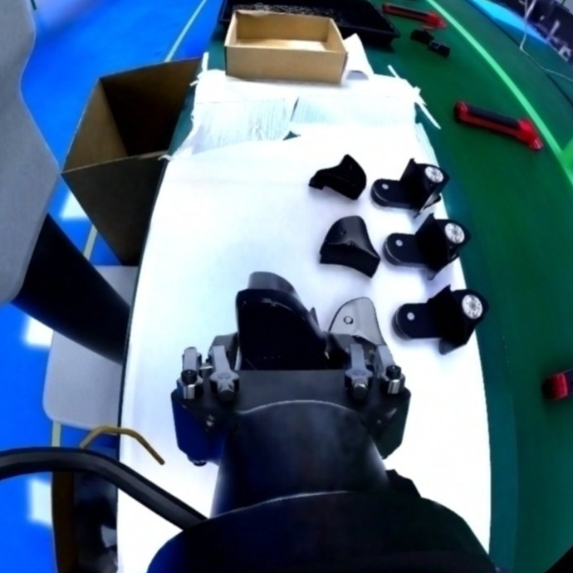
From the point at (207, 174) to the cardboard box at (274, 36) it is 46.8cm.
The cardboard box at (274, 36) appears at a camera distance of 60.4cm.
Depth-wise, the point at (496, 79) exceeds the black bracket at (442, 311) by 36.6cm.
